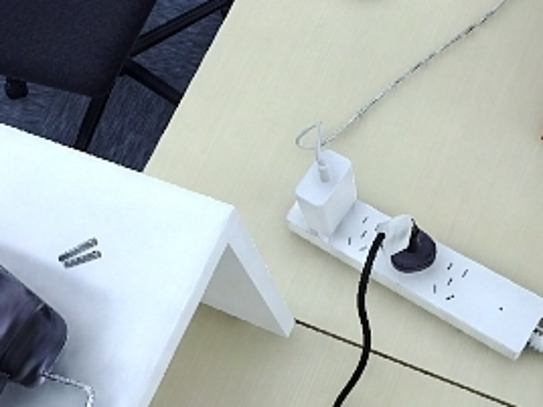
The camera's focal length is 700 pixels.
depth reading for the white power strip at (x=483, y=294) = 57.6 cm.
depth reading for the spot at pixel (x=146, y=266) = 39.2 cm.
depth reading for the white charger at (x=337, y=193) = 57.5 cm.
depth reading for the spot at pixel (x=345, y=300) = 62.1 cm.
